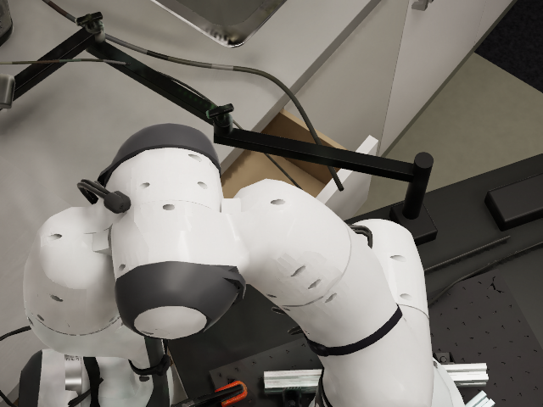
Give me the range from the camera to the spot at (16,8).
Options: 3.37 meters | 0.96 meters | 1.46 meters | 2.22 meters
2.22 meters
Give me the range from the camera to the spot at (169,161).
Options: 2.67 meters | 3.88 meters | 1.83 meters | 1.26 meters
1.26 meters
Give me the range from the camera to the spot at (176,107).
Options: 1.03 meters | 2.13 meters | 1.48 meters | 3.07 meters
2.13 meters
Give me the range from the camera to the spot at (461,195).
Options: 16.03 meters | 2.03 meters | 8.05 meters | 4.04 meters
2.03 meters
